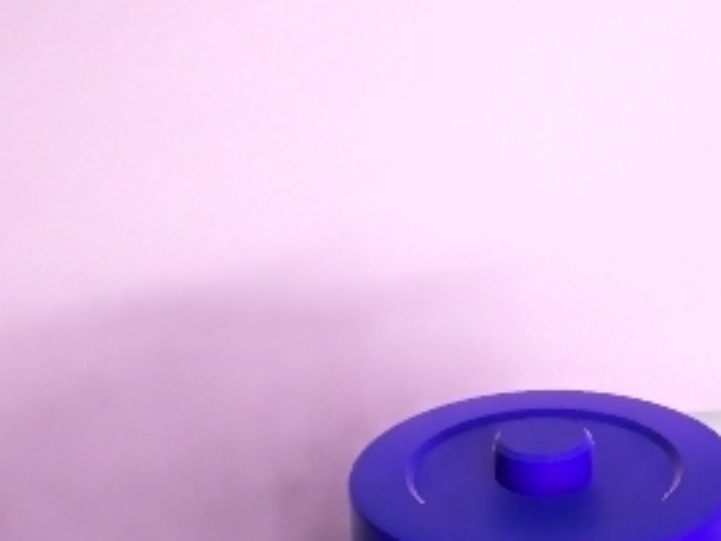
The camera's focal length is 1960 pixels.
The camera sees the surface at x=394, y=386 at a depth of 21.2 centimeters.
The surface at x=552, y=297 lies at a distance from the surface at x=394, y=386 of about 2.0 centimeters.
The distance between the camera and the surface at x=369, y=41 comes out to 19.9 centimeters.
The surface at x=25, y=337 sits 21.3 centimeters from the camera.
